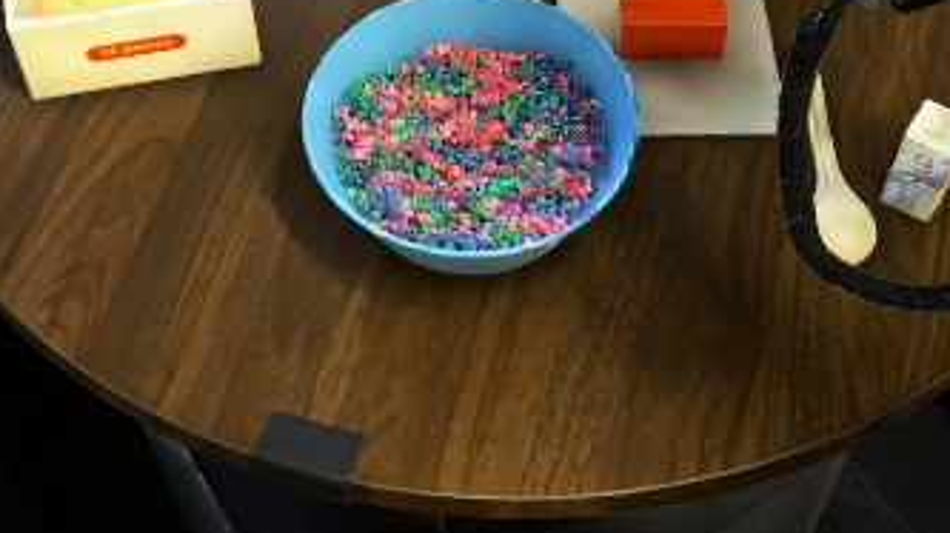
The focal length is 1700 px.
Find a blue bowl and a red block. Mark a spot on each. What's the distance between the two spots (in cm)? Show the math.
Blue bowl: pixel (557, 38), depth ~ 93.0 cm
Red block: pixel (697, 12), depth ~ 96.7 cm
Difference in the image plane ~ 8.3 cm
Depth difference = 96.7 - 93.0 = 3.7 cm
Straight-line distance = sqrt(difference in the image plane**2 + depth difference**2) = sqrt(8.3**2 + 3.7**2) = 9.1 cm
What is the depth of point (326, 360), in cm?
88.1
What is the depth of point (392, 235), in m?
0.843
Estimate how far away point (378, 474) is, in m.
0.847
